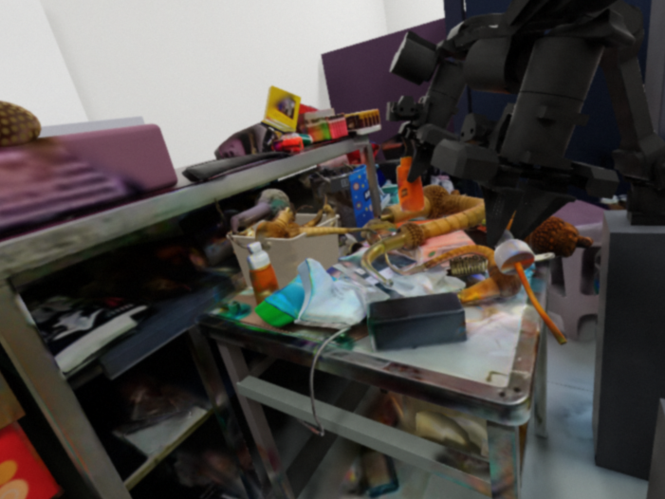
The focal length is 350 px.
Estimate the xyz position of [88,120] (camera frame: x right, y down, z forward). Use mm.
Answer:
(-833, -456, 1249)

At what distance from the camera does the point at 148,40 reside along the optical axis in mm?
1382

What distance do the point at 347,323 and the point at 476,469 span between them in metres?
0.256

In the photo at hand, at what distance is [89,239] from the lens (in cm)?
53.1

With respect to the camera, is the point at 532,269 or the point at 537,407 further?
the point at 537,407

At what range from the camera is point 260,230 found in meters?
0.651

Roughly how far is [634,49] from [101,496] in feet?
3.657

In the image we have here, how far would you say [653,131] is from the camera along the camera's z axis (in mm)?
578

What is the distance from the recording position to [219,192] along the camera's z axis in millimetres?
696

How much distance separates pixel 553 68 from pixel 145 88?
1519mm

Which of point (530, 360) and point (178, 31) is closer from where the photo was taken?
point (530, 360)

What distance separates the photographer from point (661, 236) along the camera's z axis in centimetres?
60.8

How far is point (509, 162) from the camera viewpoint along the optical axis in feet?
1.063

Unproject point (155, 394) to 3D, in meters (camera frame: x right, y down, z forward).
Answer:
(-0.376, 0.307, 0.809)

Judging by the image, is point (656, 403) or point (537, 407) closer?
point (656, 403)

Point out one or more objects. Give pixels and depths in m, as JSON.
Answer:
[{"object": "small pipe", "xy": [497, 279], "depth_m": 0.519}, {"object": "black rectangular block", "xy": [404, 331], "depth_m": 0.469}]

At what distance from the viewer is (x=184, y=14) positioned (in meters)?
1.490

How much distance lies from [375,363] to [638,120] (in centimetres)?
63.8
